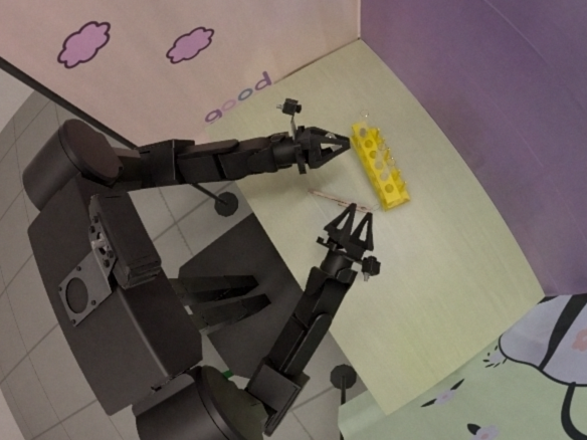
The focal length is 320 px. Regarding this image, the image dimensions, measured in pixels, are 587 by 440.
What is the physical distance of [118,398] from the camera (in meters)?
0.269

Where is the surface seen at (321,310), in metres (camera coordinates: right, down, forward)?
(0.053, 0.176, 0.603)

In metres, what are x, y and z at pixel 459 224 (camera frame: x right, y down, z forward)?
(0.465, 0.007, 0.815)

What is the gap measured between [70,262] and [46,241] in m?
0.057

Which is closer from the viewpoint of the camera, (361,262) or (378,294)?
(361,262)

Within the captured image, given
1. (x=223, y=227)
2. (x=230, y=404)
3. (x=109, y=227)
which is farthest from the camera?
(x=223, y=227)

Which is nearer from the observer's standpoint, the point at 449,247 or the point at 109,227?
the point at 109,227

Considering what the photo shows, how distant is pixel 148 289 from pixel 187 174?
39.8 cm

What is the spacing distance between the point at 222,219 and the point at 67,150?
53.75 inches

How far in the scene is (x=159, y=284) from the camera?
14.43 inches

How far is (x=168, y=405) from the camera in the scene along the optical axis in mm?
282

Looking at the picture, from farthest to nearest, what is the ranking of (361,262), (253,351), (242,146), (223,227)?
1. (223,227)
2. (253,351)
3. (242,146)
4. (361,262)

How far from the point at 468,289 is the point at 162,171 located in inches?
33.25

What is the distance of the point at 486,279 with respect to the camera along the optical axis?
776 millimetres

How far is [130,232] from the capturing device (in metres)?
0.257

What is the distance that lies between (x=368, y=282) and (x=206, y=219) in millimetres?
1125

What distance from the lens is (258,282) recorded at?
135.2cm

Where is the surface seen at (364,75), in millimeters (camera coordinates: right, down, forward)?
(218, -462, 934)

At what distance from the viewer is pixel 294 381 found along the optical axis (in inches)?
22.94

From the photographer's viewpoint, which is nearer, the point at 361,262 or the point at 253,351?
the point at 361,262

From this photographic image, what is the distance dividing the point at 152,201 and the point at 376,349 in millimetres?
1528

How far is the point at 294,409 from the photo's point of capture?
1.469 m

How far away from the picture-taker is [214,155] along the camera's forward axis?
63.9 cm
